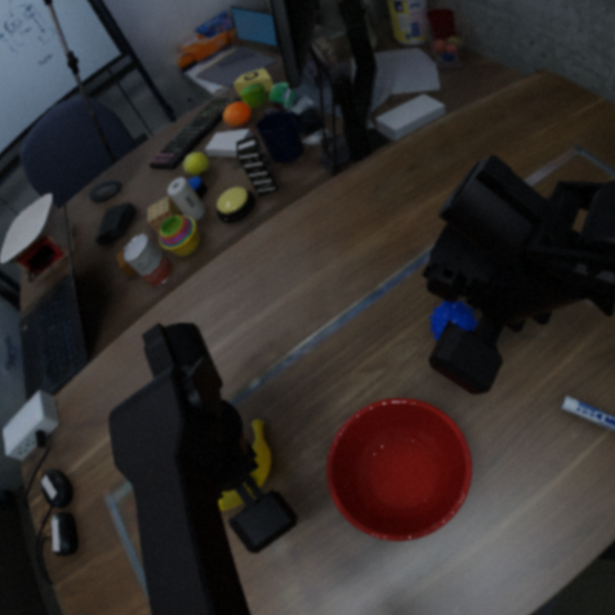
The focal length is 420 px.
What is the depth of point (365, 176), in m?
0.716
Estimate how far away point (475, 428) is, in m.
0.504
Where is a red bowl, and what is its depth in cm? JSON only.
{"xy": [386, 478], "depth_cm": 50.0}
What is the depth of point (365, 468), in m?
0.508
